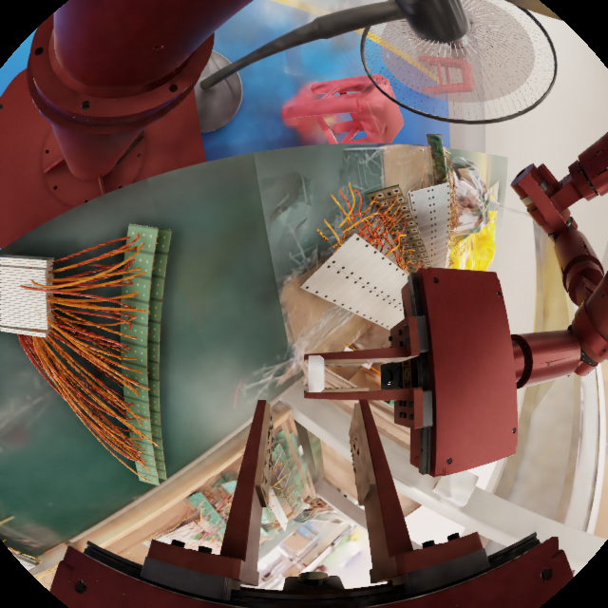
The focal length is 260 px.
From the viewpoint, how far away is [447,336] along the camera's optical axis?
155 millimetres

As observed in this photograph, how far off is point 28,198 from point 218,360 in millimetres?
568

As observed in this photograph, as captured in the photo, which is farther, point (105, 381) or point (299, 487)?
point (299, 487)

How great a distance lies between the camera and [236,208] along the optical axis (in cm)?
22.3

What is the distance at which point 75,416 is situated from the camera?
0.16m

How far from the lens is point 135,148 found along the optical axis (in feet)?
1.46

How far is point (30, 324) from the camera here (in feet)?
0.34

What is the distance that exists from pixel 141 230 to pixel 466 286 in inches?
9.25

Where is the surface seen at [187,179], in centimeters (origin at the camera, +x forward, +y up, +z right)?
(18.1, 9.9, -9.3)

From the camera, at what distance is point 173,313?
0.694 feet

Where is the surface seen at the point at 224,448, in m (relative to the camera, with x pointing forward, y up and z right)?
(0.301, -0.190, -0.104)

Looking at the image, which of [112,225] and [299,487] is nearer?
[112,225]

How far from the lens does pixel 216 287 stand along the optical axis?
23.6cm

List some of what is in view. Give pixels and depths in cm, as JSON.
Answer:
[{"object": "white oblong block", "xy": [318, 368], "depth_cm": 12.9}, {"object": "red stool", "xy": [384, 113], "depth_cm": 80.0}, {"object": "circuit board panel", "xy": [378, 311], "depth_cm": 37.0}]

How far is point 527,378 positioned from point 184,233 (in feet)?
0.98

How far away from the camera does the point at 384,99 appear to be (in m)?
0.77

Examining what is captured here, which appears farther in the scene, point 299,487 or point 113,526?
point 299,487

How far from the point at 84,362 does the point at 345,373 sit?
0.36m
